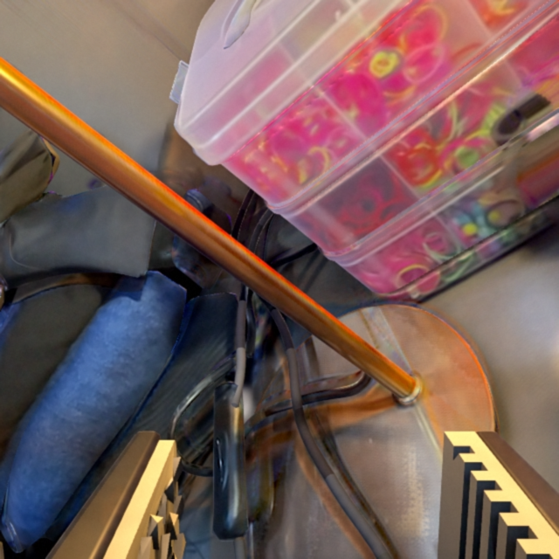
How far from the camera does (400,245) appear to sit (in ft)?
0.847

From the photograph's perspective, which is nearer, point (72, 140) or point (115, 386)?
point (72, 140)

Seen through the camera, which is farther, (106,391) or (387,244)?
(106,391)

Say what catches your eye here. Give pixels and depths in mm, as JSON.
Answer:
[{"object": "black cord", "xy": [290, 351], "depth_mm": 281}, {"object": "rolled blue jeans", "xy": [54, 433], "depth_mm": 289}]

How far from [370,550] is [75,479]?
0.554 ft

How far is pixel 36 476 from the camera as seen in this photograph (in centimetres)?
28.7

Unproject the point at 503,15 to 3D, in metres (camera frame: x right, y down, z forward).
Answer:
(0.077, -0.091, 0.187)

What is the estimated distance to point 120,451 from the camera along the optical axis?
309 mm

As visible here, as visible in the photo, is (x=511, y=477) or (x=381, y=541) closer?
(x=511, y=477)

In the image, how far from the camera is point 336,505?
23.0 centimetres

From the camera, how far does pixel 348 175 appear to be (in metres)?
0.231

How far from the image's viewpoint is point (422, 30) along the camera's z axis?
0.623ft

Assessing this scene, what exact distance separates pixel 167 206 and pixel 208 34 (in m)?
0.154

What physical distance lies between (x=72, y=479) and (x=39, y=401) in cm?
4.6

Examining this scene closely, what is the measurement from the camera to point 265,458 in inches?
10.85

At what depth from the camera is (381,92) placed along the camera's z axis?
8.09 inches

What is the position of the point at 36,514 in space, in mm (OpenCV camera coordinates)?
(-129, 125, 287)

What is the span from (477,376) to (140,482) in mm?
183
